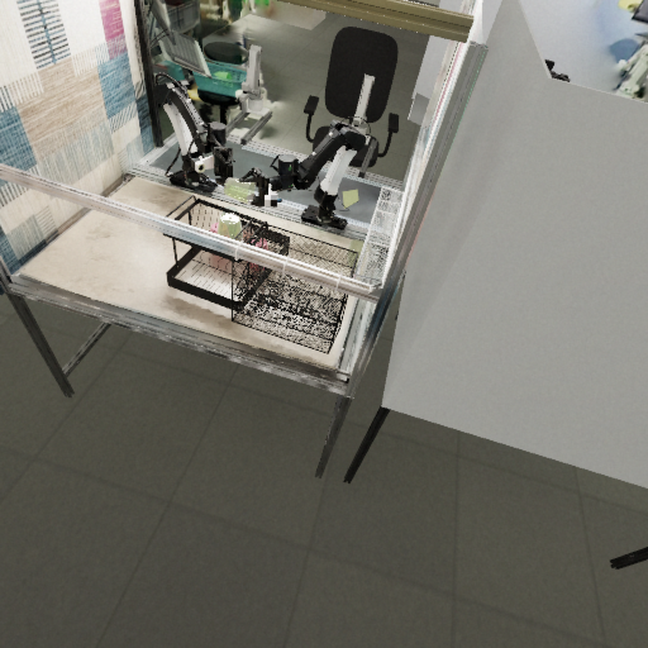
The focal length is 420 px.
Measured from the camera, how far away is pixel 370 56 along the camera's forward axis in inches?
111.94

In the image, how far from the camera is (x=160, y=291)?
1.421m

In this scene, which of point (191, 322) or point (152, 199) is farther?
point (152, 199)

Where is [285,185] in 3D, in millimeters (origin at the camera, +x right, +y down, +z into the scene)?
(-143, -513, 1536)

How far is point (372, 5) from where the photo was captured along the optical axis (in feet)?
2.005

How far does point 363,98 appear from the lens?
6.840 ft

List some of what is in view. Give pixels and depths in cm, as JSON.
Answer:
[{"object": "black dish rack", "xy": [220, 301], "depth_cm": 137.6}, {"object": "black wire tiered shelf", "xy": [305, 344], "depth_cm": 125.9}]

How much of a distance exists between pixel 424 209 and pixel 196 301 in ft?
2.893

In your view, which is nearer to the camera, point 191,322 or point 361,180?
point 191,322

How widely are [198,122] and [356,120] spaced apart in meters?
0.822

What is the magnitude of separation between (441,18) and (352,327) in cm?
102.5

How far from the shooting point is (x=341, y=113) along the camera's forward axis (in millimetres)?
3081

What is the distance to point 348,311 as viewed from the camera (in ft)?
4.921

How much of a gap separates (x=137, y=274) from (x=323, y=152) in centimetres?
80.3

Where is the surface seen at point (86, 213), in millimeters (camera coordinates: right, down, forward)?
(-970, -453, 1697)

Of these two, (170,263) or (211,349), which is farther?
(170,263)

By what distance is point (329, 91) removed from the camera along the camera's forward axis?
300.1cm

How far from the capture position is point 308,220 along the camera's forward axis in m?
1.821
